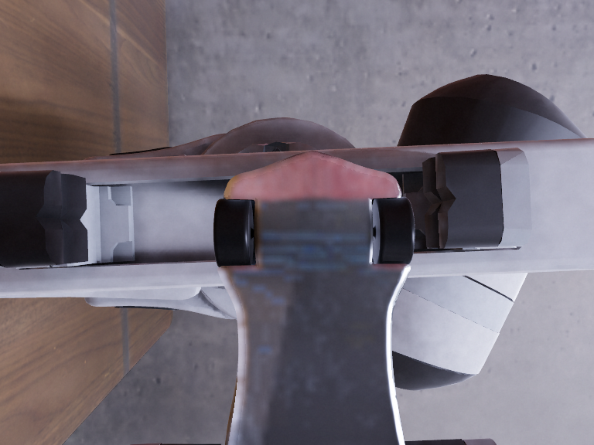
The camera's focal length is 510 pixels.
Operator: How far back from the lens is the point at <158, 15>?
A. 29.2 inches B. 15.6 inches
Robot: A
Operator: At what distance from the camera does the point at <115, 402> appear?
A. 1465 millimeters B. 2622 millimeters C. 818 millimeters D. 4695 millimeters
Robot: C
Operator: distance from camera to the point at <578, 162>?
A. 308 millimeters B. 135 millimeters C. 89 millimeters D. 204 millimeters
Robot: B
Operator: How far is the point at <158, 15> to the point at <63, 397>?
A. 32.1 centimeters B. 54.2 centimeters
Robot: B
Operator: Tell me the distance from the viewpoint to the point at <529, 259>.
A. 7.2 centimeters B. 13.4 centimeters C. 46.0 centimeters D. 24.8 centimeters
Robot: B
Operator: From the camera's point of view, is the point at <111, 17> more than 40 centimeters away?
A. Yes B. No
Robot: A
